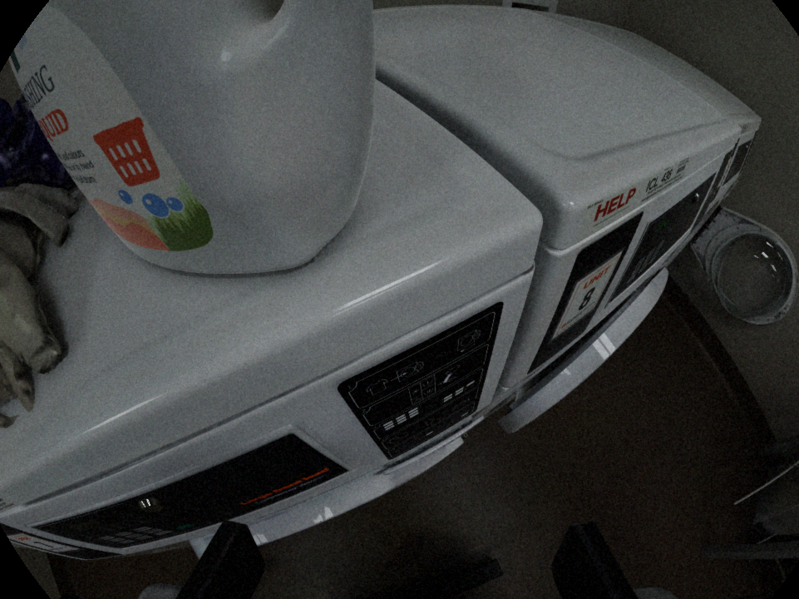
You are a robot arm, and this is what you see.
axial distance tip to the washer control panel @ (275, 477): 0.114 m
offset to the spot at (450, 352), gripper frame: right 0.025 m, then up 0.009 m, then forward 0.122 m
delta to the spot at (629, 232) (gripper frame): right 0.199 m, then up 0.092 m, then forward 0.185 m
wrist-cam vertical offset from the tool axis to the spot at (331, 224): up 0.085 m
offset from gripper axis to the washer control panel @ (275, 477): left 0.104 m, then down 0.097 m
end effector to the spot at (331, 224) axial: 0.072 m
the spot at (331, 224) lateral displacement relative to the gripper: left 0.033 m
